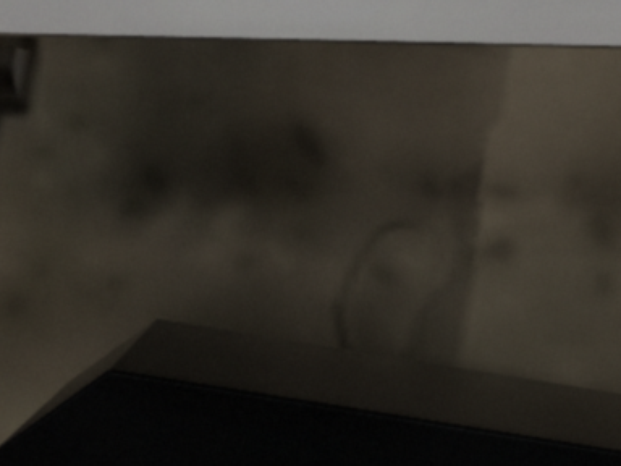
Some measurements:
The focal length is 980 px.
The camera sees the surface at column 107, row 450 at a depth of 57.6 cm.
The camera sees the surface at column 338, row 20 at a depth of 10.3 cm.
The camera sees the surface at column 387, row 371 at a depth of 71.9 cm.
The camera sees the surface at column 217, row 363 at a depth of 64.5 cm.
